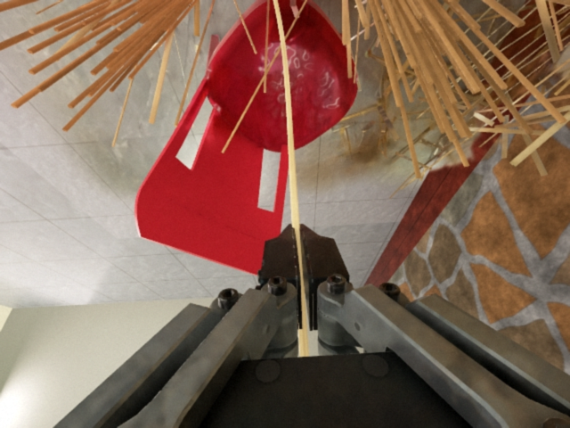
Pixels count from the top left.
In this photo, does the sticks seen at 166,12 lie less than 80 mm from the point the shot was taken from?
A. Yes
B. No
Answer:
B.
Which of the two, the spot at pixel 234,292 or the spot at pixel 175,212, is further from the camera?
A. the spot at pixel 234,292
B. the spot at pixel 175,212
Answer:
B.
what depth is the spot at pixel 262,73 at
A. 2222 mm
B. 1104 mm
C. 548 mm
Answer:
C.
